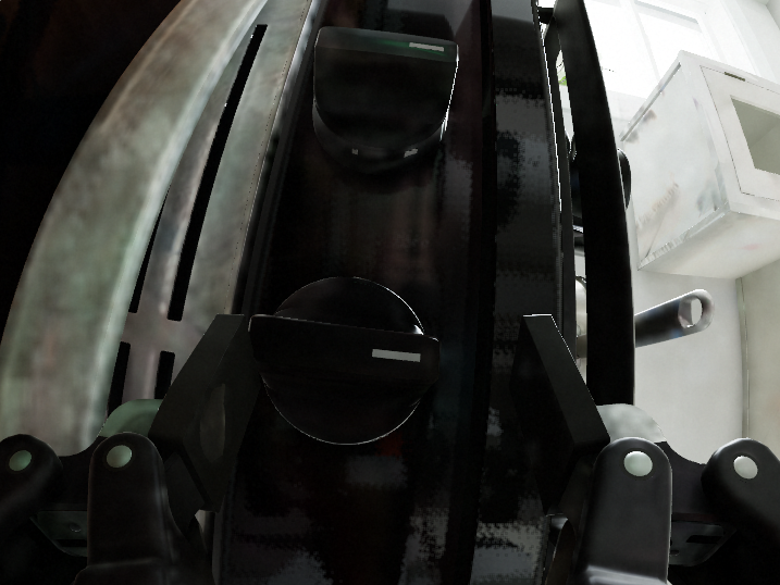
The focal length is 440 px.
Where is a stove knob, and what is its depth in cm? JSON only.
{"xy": [313, 376], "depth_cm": 10.9}
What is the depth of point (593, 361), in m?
0.160
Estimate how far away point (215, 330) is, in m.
0.087
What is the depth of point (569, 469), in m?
0.061
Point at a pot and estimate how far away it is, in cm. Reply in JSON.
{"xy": [651, 326], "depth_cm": 28.2}
